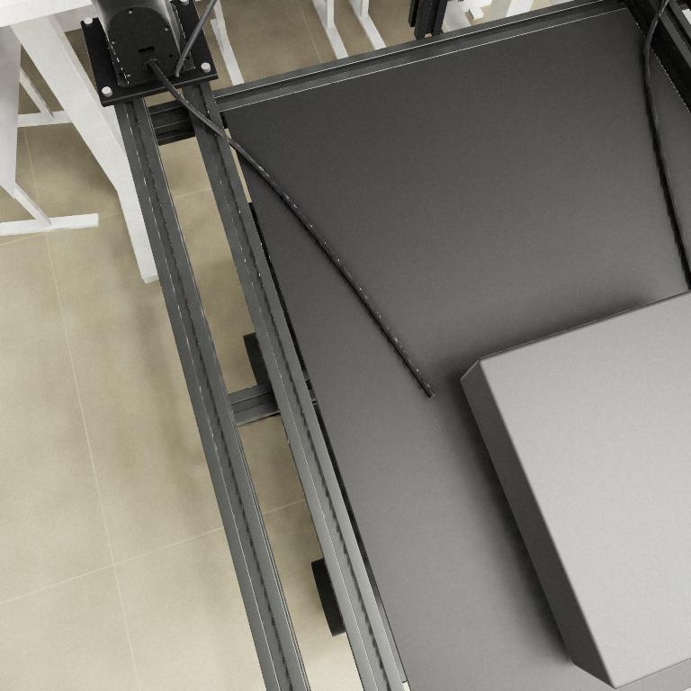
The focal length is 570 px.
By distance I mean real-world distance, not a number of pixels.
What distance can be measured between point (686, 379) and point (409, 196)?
310 mm

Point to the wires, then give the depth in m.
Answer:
(655,131), 0.626 m

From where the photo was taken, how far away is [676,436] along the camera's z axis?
463 mm

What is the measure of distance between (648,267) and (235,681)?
1.06 metres

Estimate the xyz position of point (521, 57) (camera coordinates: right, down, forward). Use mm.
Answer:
(202, -331, 657)

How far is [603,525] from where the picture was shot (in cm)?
44.2

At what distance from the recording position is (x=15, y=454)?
1240 mm

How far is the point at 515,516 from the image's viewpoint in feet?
1.66

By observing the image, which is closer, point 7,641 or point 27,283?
point 7,641

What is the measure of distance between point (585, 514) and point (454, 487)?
0.371 feet

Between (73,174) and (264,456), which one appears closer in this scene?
(264,456)

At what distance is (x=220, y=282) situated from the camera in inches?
53.89

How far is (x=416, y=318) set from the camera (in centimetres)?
56.1

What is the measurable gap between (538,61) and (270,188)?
34.5 cm

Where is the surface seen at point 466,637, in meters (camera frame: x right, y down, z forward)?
(0.102, 0.245, 0.480)

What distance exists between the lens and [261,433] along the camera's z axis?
1.27m

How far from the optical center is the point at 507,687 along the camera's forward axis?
46.9 centimetres

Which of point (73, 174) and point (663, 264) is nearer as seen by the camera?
point (663, 264)
